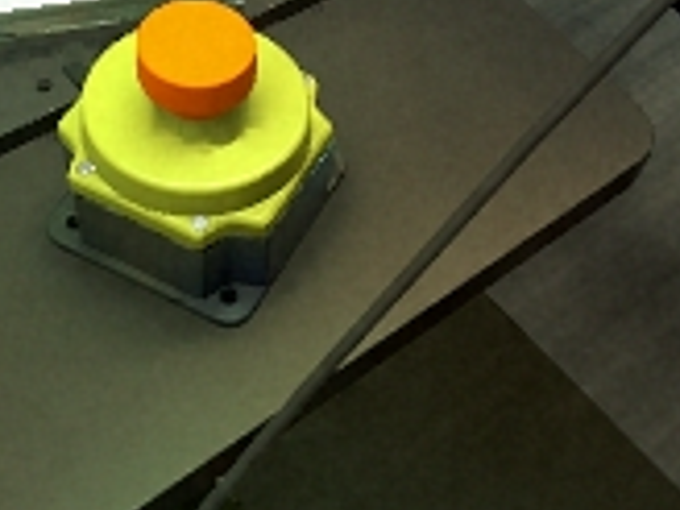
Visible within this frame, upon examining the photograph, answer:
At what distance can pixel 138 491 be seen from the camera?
407mm

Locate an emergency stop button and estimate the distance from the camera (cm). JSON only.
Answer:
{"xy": [238, 126], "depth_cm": 41.1}

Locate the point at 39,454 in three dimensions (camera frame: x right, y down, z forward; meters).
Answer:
(-0.098, 0.065, 0.411)

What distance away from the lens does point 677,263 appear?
151.0cm

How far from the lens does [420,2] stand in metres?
0.54

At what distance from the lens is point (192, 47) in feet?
1.28

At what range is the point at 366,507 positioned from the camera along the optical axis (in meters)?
1.30

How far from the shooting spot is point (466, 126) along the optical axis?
1.653ft

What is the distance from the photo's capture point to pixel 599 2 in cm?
175.4

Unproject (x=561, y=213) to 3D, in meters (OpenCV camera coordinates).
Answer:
(0.091, -0.017, 0.484)

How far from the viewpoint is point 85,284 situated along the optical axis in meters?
0.45

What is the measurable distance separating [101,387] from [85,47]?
0.481 feet
